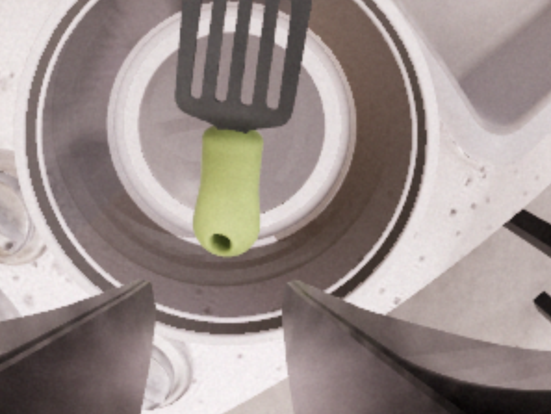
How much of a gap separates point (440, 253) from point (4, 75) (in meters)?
0.204

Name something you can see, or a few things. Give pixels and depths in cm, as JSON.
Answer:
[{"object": "spatula", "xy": [216, 216], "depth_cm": 14.0}]

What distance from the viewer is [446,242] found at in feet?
0.634

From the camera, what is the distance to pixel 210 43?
122mm

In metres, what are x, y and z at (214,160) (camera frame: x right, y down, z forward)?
(-0.018, -0.013, 0.132)

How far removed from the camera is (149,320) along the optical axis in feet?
0.302

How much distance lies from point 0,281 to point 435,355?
212 mm

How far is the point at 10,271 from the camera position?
0.623ft

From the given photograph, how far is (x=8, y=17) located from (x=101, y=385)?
0.170 metres

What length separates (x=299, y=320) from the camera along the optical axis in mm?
79

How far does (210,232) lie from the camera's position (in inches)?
5.64

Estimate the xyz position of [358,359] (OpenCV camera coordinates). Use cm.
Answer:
(0.9, 1.6, 4.6)

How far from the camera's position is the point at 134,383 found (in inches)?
3.06

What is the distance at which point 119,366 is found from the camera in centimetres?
6.8
